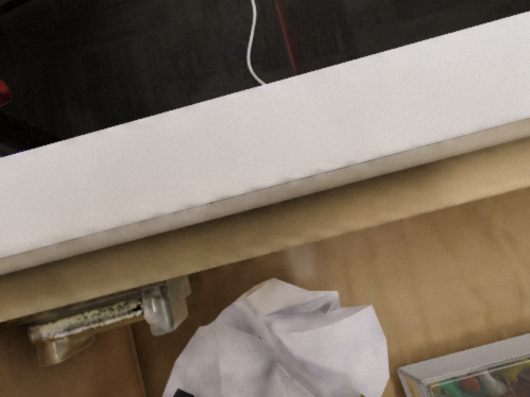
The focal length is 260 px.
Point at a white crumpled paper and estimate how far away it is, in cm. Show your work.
Position in the image: (270, 341)
Endpoints: (167, 381), (387, 381)
Span in pixels = 387 - 167 = 220 px
Actual span ~ 7.0 cm
Distance from the camera = focal length * actual span / span in pixels = 260 * 7.0 / 220 = 8.3 cm
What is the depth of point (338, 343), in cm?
7.1
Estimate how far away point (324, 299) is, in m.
0.08
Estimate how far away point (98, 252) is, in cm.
6.9
